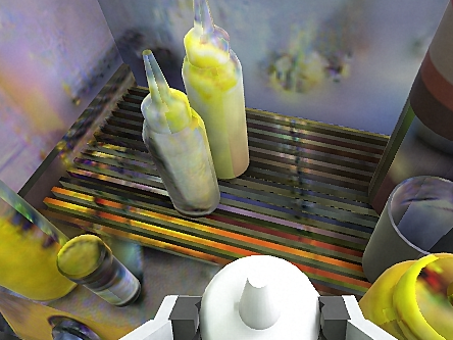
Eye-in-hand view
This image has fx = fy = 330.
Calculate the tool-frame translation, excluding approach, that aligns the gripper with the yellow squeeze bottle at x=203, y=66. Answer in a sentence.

It's 4.8 cm to the left and 10.2 cm up in the gripper's frame.

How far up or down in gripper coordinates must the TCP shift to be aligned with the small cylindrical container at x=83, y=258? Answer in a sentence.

The up/down offset of the small cylindrical container at x=83, y=258 from the tool axis, in the gripper's frame, is 3.4 cm down.

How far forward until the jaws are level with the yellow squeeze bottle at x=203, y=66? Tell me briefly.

17.3 cm from the fingertips.

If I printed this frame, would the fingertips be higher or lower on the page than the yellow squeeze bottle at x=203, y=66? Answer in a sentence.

In the frame, the fingertips appear lower than the yellow squeeze bottle at x=203, y=66.

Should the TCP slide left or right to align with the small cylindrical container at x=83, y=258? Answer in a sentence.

That's left.

